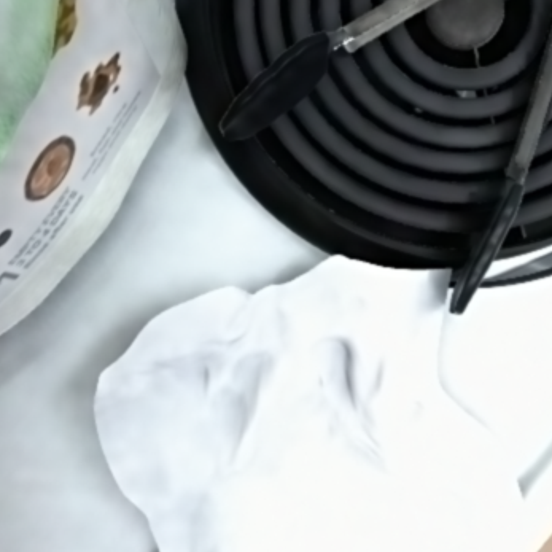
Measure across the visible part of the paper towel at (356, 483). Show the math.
Actual size ≈ 14.2 cm
Endpoints: (145, 513), (508, 462)
Size in pixels = √((508 − 145)² + (513 − 462)²) = 367 px
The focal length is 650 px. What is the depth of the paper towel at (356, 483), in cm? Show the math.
Depth = focal length × actual size / size in pixels = 650 × 14.2 / 367 = 25.1 cm
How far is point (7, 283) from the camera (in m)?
0.223
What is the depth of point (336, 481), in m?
0.263
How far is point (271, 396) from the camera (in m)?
0.248
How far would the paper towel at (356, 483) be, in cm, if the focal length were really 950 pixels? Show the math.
Depth = focal length × actual size / size in pixels = 950 × 14.2 / 367 = 36.8 cm
